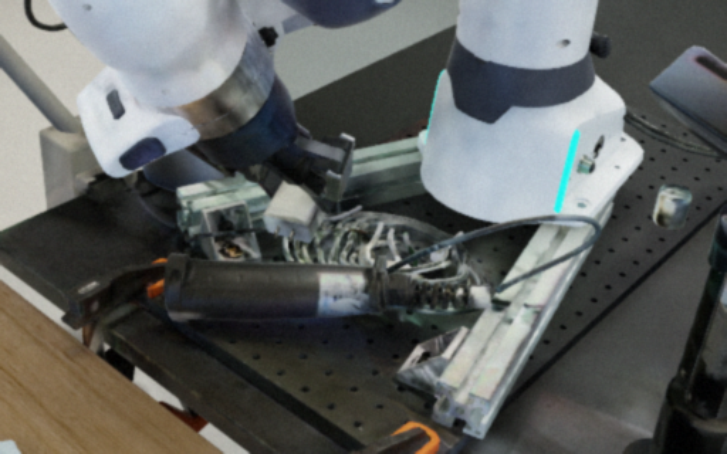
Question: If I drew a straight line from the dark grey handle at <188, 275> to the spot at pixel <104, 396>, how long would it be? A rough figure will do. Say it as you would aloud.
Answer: Eleven centimetres.

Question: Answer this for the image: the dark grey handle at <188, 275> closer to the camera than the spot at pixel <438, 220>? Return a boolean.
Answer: True

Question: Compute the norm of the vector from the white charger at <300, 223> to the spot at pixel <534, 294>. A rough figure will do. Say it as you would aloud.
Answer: Nineteen centimetres.

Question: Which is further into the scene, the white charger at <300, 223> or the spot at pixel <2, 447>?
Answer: The white charger at <300, 223>.

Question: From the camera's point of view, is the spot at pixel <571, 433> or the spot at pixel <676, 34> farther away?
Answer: The spot at pixel <676, 34>.

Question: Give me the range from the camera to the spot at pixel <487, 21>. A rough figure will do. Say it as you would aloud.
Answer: Eighty-six centimetres.

